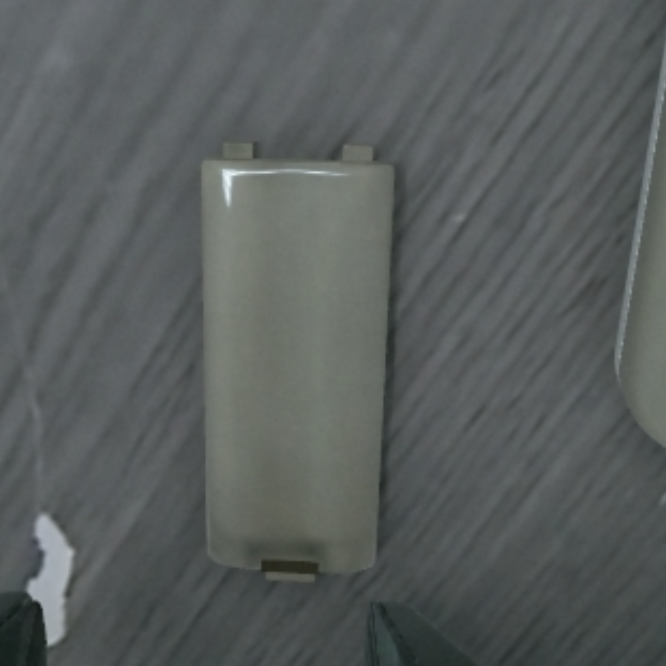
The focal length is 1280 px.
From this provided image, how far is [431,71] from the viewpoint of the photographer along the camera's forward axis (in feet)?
0.509

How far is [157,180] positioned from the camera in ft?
0.531

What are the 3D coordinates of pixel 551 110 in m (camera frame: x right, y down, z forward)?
(0.027, -0.027, 0.157)

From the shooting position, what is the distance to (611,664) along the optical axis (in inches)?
7.59

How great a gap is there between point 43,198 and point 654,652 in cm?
11.0

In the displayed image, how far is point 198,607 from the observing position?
7.50 inches

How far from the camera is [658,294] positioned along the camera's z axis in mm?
149

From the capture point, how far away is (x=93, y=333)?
0.563 ft

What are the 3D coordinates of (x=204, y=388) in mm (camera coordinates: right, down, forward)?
(-18, 8, 175)

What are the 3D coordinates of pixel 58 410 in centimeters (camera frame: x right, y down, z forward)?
(-3.8, 1.1, 17.7)

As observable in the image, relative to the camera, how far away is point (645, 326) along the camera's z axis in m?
0.152

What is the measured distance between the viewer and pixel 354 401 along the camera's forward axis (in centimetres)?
16.8

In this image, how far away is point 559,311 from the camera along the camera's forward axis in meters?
0.168

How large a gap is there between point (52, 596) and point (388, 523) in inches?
2.05

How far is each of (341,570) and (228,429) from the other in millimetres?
27

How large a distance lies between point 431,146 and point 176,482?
0.060m
